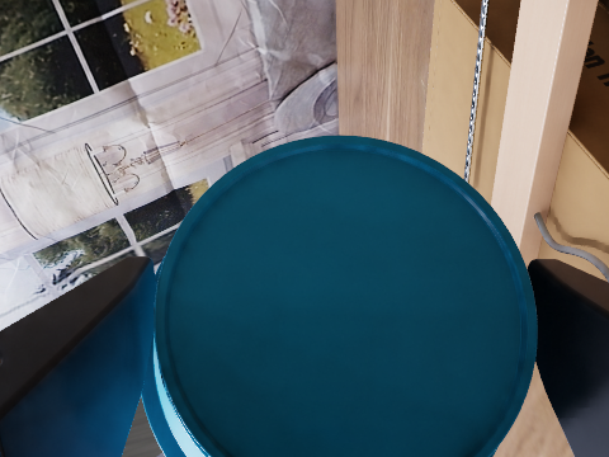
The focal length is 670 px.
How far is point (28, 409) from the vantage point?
2.60 inches

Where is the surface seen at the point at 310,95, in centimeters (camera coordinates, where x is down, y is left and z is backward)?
(-17.4, -0.7, -87.5)

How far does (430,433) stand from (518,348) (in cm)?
1.7

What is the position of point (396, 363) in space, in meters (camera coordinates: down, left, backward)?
(0.019, -0.013, -0.094)

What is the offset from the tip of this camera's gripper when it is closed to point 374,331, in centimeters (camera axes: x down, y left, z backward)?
(0.5, -0.6, 1.7)

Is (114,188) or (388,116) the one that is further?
(114,188)

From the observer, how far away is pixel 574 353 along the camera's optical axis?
0.312 feet

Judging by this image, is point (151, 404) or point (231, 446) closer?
point (231, 446)

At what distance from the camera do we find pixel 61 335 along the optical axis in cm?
7.7

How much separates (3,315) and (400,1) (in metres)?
0.691

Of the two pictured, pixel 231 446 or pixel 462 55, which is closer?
pixel 231 446

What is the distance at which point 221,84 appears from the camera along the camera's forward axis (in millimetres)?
786

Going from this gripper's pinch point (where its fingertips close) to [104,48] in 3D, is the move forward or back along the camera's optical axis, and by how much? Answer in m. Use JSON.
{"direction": "forward", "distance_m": 0.577}

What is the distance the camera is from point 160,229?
3.064ft

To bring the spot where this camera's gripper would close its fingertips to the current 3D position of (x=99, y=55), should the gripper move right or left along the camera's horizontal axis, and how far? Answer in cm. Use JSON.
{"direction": "left", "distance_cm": 21.9}

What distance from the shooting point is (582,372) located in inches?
3.67

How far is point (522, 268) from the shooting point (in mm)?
98

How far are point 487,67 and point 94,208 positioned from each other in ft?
2.018

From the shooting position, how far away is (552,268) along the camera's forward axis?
104 mm

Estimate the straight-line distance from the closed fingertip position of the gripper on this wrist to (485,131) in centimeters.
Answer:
25.9

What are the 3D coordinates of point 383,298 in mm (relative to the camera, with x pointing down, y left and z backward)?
(10, -11, -97)

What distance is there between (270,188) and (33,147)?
696 mm

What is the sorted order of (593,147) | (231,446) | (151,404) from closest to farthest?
1. (231,446)
2. (151,404)
3. (593,147)

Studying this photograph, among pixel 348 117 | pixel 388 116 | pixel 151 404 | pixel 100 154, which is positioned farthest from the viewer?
pixel 348 117

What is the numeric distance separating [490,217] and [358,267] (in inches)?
0.82

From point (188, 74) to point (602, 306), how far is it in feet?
2.335

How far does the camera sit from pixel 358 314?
0.315ft
